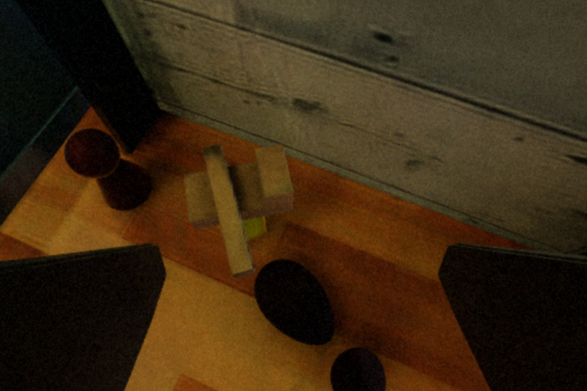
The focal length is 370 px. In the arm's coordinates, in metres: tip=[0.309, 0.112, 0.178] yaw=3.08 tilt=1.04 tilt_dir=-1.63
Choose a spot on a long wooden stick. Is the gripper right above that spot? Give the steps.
Long wooden stick: pixel (216, 165)
Spot straight below the gripper: (294, 304)
Gap right in the picture ≈ -0.041 m
Gap up in the picture ≈ 0.066 m
Picture right, in the arm's axes = (cos(yaw), sin(yaw)) = (cos(3.08), sin(3.08)) = (-0.998, 0.062)
Picture up, in the arm's axes = (-sin(yaw), cos(yaw)) = (-0.062, -0.998)
Move = gap right × picture right + gap up × picture up = -0.041 × (-0.998, 0.062) + 0.066 × (-0.062, -0.998) = (0.037, -0.068) m
Target = tip + move = (0.309, 0.112) + (0.037, -0.068) = (0.346, 0.044) m
Length of the move = √(0.037² + (-0.068)²) = 0.077 m
Lined up (within 0.02 m)? 0.077 ≥ 0.02, so no
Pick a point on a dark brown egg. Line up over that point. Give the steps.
Dark brown egg: pixel (274, 285)
Spot straight below the gripper: (294, 304)
Gap right in the picture ≈ -0.012 m
Gap up in the picture ≈ 0.010 m
Picture right, in the arm's axes = (cos(yaw), sin(yaw)) = (cos(3.08), sin(3.08)) = (-0.998, 0.062)
Picture up, in the arm's axes = (-sin(yaw), cos(yaw)) = (-0.062, -0.998)
Move = gap right × picture right + gap up × picture up = -0.012 × (-0.998, 0.062) + 0.010 × (-0.062, -0.998) = (0.011, -0.011) m
Target = tip + move = (0.309, 0.112) + (0.011, -0.011) = (0.320, 0.101) m
Length of the move = √(0.011² + (-0.011)²) = 0.016 m
Lined up before the move (within 0.02 m)? 0.016 < 0.02, so yes
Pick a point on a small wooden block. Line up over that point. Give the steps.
Small wooden block: pixel (271, 182)
Spot straight below the gripper: (294, 304)
Gap right in the picture ≈ -0.012 m
Gap up in the picture ≈ 0.054 m
Picture right, in the arm's axes = (cos(yaw), sin(yaw)) = (cos(3.08), sin(3.08)) = (-0.998, 0.062)
Picture up, in the arm's axes = (-sin(yaw), cos(yaw)) = (-0.062, -0.998)
Move = gap right × picture right + gap up × picture up = -0.012 × (-0.998, 0.062) + 0.054 × (-0.062, -0.998) = (0.009, -0.055) m
Target = tip + move = (0.309, 0.112) + (0.009, -0.055) = (0.318, 0.057) m
Length of the move = √(0.009² + (-0.055)²) = 0.056 m
Lined up before the move (within 0.02 m)? 0.056 ≥ 0.02, so no
